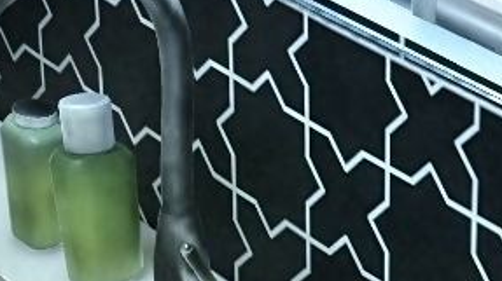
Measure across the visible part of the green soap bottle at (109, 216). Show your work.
True size ≈ 7.2 cm
Endpoints: (59, 220), (139, 214)
Size in the image = sqrt((139 - 59)^2 + (220 - 214)^2) = 80 px
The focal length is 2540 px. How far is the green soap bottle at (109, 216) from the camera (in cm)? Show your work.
Distance from the camera = focal length * true size / size in the image = 2540 * 7.2 / 80 = 228.6 cm
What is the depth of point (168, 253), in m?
2.120
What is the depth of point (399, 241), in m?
2.030
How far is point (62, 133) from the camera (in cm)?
229.7
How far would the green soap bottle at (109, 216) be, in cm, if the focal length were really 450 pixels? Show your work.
Distance from the camera = focal length * true size / size in the image = 450 * 7.2 / 80 = 40.5 cm
